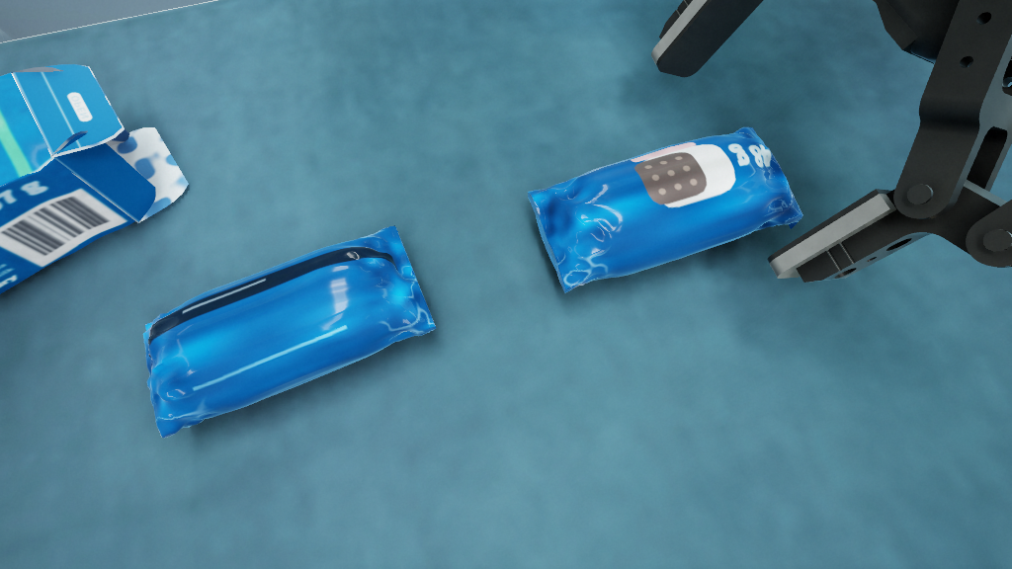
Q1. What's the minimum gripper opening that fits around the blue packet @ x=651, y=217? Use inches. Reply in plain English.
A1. 1.6 inches

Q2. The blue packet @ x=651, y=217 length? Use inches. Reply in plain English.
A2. Roughly 3.7 inches at its longest.

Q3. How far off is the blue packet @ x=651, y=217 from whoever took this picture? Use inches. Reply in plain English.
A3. 7.3 inches or so.

